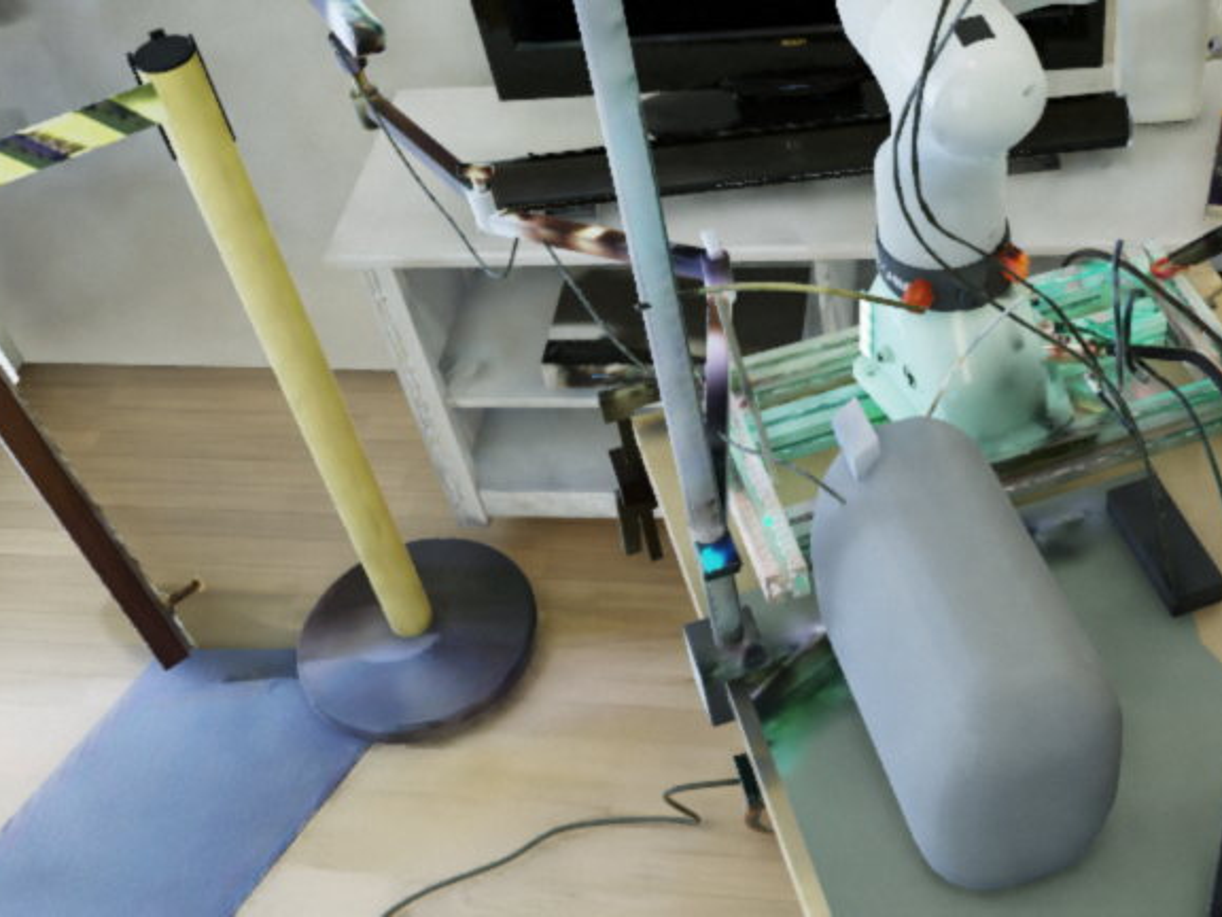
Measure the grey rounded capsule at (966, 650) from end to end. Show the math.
Real span ≈ 35.3 cm
Edge pixels: (867, 418), (1059, 867)
Span in pixels = √((1059 − 867)² + (867 − 418)²) = 488 px
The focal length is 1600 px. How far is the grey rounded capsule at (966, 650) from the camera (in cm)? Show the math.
Depth = focal length × real span / span in pixels = 1600 × 35.3 / 488 = 115.7 cm
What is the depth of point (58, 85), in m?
2.436
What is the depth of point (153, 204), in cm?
259.1
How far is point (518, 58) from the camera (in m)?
2.064
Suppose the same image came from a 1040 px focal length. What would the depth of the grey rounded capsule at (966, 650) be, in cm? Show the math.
Depth = focal length × real span / span in pixels = 1040 × 35.3 / 488 = 75.2 cm
